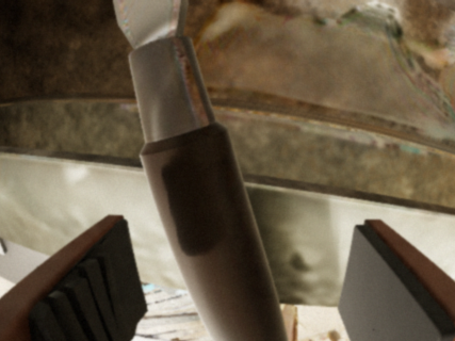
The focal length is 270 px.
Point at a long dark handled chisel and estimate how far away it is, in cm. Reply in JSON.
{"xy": [175, 104], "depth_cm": 5.9}
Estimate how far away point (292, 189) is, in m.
0.094
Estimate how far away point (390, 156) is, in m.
0.154
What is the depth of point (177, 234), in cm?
7.1
